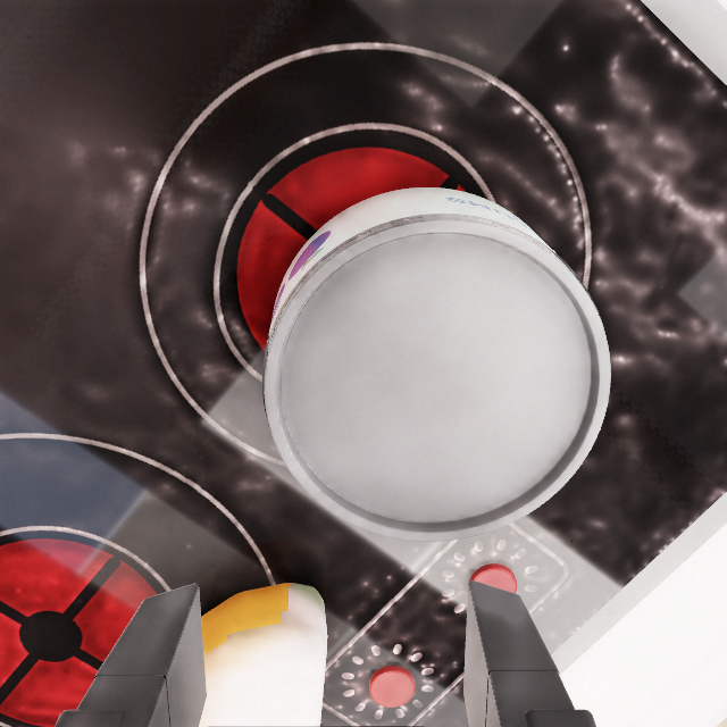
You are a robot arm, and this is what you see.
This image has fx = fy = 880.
The depth gap between the spot at pixel (493, 699) and the farther spot at pixel (244, 649) is 51 millimeters.
The real-world distance between the spot at pixel (493, 699) and the spot at pixel (383, 282) is approximately 71 millimeters.
The estimated depth of the spot at pixel (383, 282) from the camera is 154 millimeters.
Ranking the spot at pixel (536, 705) and the spot at pixel (578, 317) by depth, the farther comes out as the spot at pixel (578, 317).
The camera is separated from the spot at pixel (266, 373) by 156 millimeters.
